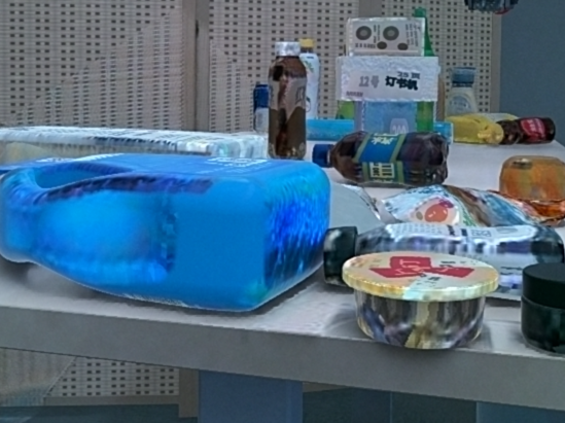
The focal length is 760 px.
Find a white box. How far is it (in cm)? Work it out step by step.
Location: (355, 71)
Edge pixels: (335, 79), (438, 79)
Size in the image = 438 − 335 = 103 px
Actual size ≈ 13.5 cm
Distance from the camera = focal length × actual size / size in the image = 760 × 13.5 / 103 = 99.6 cm
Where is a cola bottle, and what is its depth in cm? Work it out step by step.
Location: (394, 166)
Edge pixels: (327, 159), (446, 159)
Size in the image = 446 − 327 = 119 px
Actual size ≈ 14.2 cm
Distance from the camera = focal length × actual size / size in the image = 760 × 14.2 / 119 = 90.7 cm
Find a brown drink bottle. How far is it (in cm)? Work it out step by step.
Location: (291, 108)
Edge pixels: (268, 107), (306, 107)
Size in the image = 306 − 268 = 38 px
Actual size ≈ 5.8 cm
Distance from the camera = focal length × actual size / size in the image = 760 × 5.8 / 38 = 116.0 cm
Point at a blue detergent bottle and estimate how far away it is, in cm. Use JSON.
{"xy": [190, 225], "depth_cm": 40.0}
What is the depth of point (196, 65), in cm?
192.6
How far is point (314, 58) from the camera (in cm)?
171.9
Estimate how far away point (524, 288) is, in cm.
36.1
